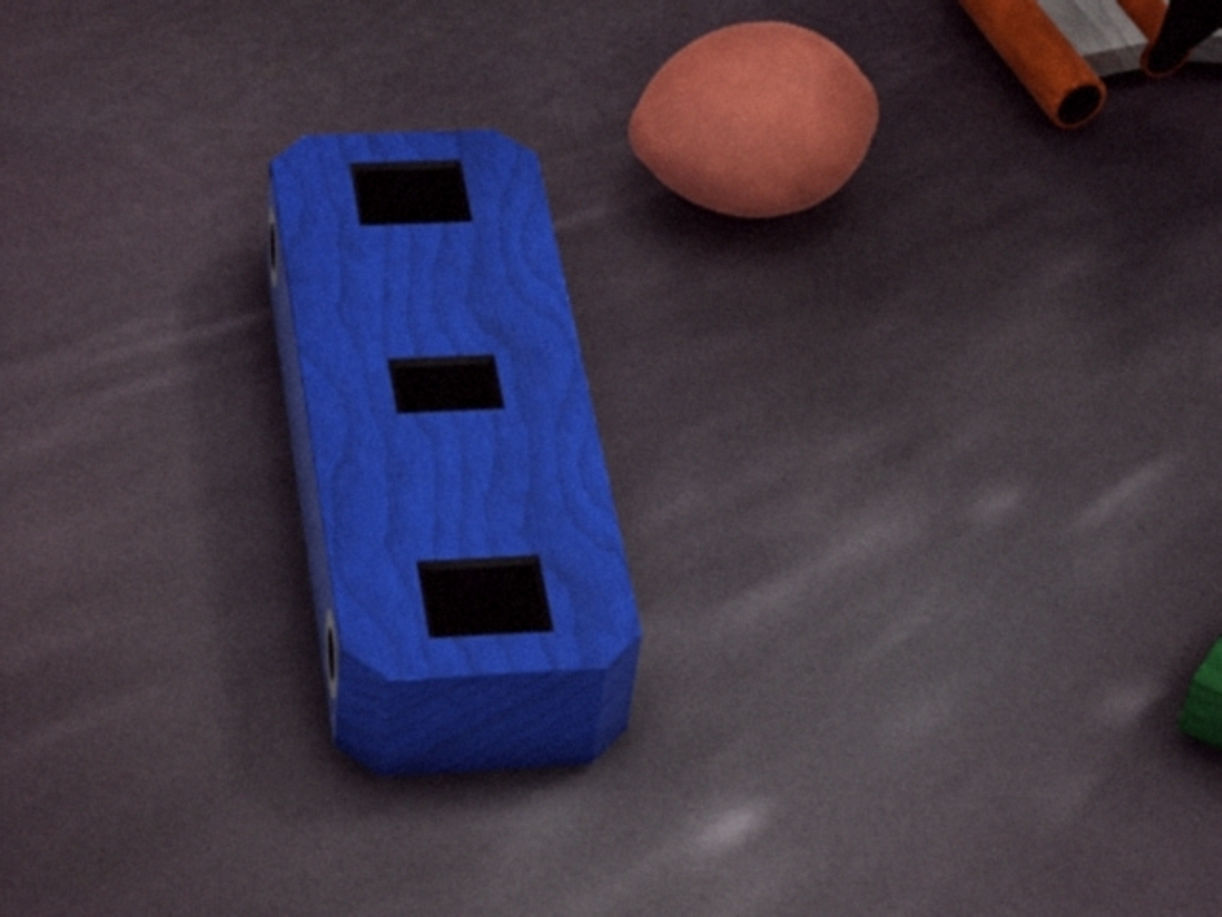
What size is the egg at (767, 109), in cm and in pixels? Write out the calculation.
Real span: about 4.6 cm
Edges: (681, 196), (834, 44)
Span in pixels = sqrt((834 - 681)^2 + (196 - 44)^2) = 216 px
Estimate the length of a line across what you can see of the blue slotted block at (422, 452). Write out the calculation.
Real span: about 6.0 cm
Edges: (295, 471), (597, 428)
Span in pixels = sqrt((597 - 295)^2 + (471 - 428)^2) = 305 px
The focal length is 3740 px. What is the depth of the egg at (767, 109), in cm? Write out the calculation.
Distance from the camera = focal length * real span / span in pixels = 3740 * 4.6 / 216 = 79.6 cm
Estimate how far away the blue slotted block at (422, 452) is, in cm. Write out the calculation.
Distance from the camera = focal length * real span / span in pixels = 3740 * 6.0 / 305 = 73.6 cm
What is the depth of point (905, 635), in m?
0.737
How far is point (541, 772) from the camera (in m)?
0.704
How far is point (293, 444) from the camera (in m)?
0.753
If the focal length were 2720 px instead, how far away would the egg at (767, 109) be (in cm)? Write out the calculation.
Distance from the camera = focal length * real span / span in pixels = 2720 * 4.6 / 216 = 57.9 cm
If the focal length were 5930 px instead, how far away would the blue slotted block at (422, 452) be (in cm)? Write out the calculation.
Distance from the camera = focal length * real span / span in pixels = 5930 * 6.0 / 305 = 116.7 cm
